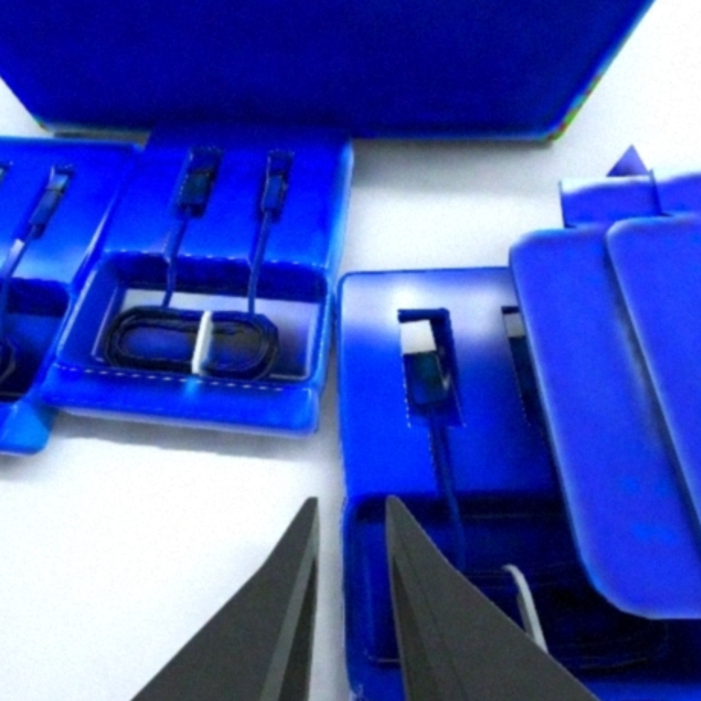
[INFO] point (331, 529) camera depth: 120 mm
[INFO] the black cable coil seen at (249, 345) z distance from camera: 132 mm
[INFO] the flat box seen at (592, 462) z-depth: 87 mm
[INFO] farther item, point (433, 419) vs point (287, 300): Point (287, 300)
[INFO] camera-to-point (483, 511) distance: 120 mm
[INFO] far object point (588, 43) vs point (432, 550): Point (588, 43)
